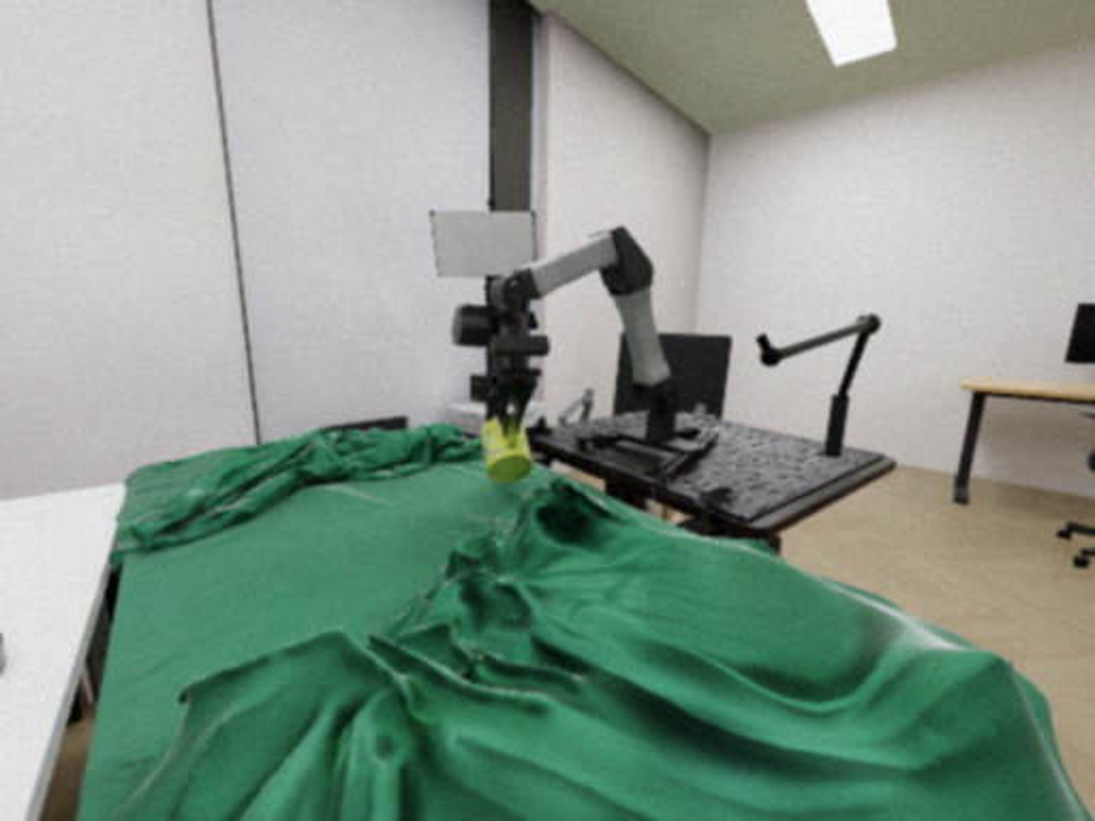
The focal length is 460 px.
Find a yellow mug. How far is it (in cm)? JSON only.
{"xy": [510, 467], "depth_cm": 83.5}
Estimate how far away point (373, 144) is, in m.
1.965
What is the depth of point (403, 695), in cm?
33.4
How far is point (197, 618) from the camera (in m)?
0.503
